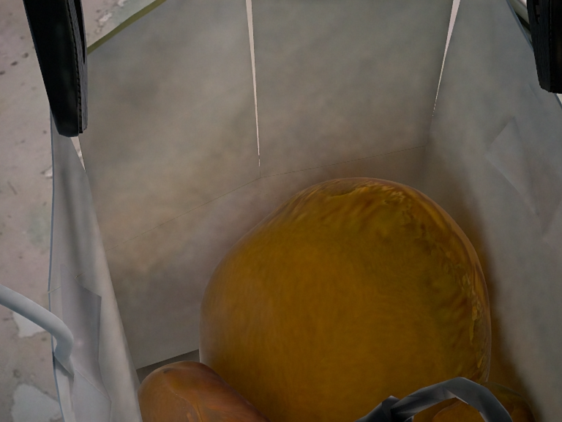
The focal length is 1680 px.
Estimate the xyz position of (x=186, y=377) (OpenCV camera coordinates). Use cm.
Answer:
(-3.0, 5.4, 54.2)

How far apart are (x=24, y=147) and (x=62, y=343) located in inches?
12.89

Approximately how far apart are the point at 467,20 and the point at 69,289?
0.128 m

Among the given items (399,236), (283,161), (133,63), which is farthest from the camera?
(283,161)

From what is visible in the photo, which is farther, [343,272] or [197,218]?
[197,218]

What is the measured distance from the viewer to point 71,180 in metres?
0.427

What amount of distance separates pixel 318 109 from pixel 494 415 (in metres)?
0.283

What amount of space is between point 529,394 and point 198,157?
12.1 cm

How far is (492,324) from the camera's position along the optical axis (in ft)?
1.707

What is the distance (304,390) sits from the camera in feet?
1.685

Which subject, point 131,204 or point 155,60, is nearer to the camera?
point 155,60

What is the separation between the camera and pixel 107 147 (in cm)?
45.8

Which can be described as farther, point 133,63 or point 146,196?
point 146,196

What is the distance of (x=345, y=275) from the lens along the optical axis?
485 mm

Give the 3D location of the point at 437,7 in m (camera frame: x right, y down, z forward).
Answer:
(0.042, -0.055, 0.454)

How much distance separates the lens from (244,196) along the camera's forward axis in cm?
53.8

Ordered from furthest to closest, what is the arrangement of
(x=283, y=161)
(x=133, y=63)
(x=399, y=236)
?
(x=283, y=161) > (x=399, y=236) > (x=133, y=63)

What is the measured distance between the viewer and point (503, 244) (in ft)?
1.585

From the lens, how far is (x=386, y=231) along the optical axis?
0.485 m

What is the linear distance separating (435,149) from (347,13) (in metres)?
0.085

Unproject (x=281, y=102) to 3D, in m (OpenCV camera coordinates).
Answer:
(0.000, -0.032, 0.490)

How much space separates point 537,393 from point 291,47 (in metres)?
0.126

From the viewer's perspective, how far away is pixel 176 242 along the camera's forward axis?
54.4 cm
